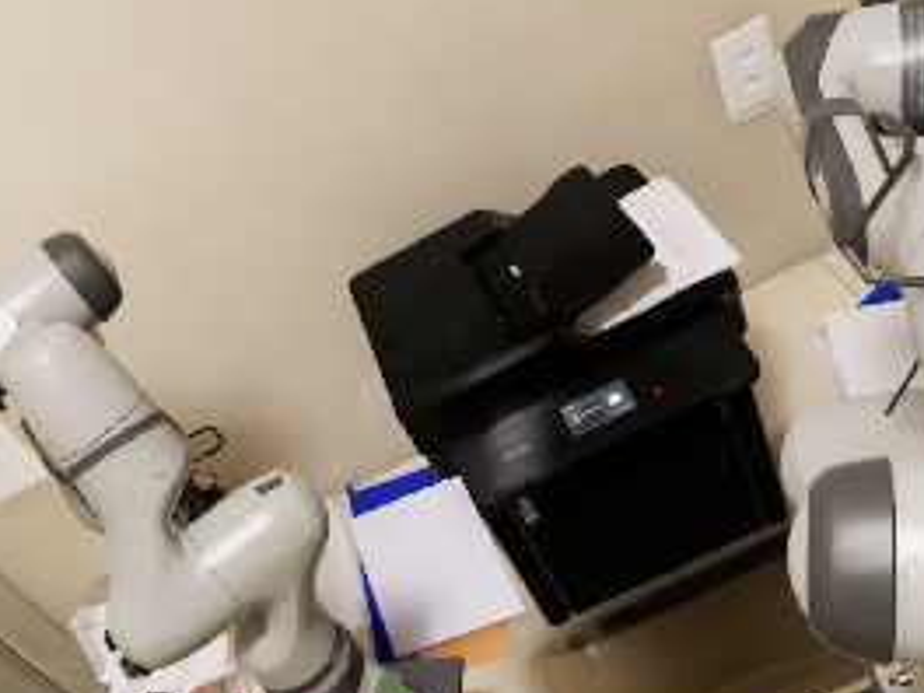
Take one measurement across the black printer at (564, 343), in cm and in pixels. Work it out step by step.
Real span ≈ 53.5 cm
Opposite edges: (505, 213), (668, 570)
Apparent span = √((668 - 505)² + (570 - 213)²) = 392 px
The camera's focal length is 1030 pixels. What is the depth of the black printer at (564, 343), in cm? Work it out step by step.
Distance = focal length · real span / apparent span = 1030 · 53.5 / 392 = 140.6 cm
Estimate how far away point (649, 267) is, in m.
1.296
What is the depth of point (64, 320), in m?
1.022
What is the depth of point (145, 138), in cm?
139.5
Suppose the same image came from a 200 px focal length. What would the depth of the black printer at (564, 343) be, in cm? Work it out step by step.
Distance = focal length · real span / apparent span = 200 · 53.5 / 392 = 27.3 cm
